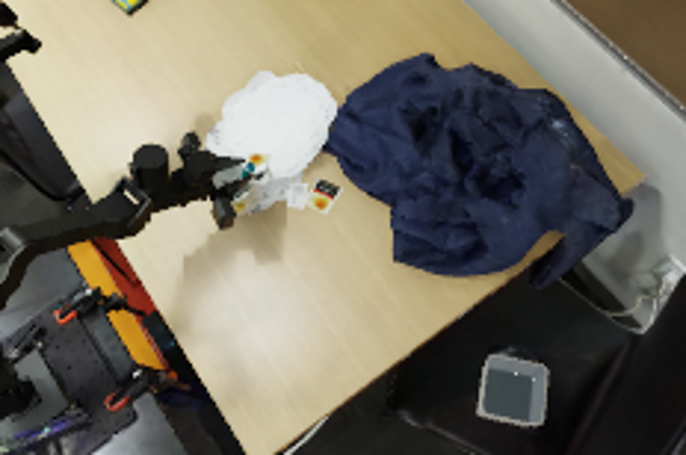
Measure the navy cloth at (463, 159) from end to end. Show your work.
Real span ≈ 55.4 cm
Opposite edges: (395, 62), (550, 283)
Apparent span = √((550 − 395)² + (283 − 62)²) = 270 px
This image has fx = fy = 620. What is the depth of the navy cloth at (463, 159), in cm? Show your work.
Depth = focal length × real span ÷ apparent span = 620 × 55.4 ÷ 270 = 127.2 cm
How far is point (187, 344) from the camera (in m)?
1.21
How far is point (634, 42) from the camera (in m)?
1.00
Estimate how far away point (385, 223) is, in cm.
122.1
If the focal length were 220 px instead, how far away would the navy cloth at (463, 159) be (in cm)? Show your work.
Depth = focal length × real span ÷ apparent span = 220 × 55.4 ÷ 270 = 45.1 cm
